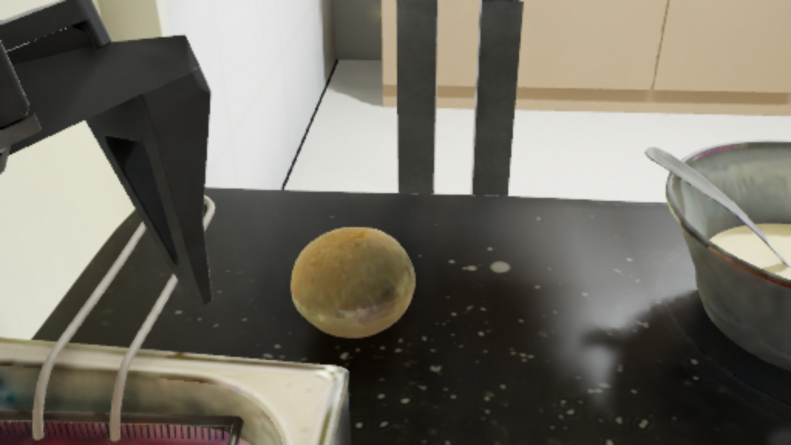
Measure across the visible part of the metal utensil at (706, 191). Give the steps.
Actual size ≈ 10.3 cm
Edges: (649, 146), (773, 244)
Size in pixels = sqrt((773 - 649)^2 + (244 - 146)^2) = 158 px
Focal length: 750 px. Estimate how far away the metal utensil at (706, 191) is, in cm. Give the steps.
Distance from the camera = focal length * actual size / size in pixels = 750 * 10.3 / 158 = 48.9 cm
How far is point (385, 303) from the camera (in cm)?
46.1
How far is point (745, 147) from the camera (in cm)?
53.8
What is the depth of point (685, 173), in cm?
49.5
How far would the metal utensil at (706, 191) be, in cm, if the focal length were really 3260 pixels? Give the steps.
Distance from the camera = focal length * actual size / size in pixels = 3260 * 10.3 / 158 = 212.5 cm
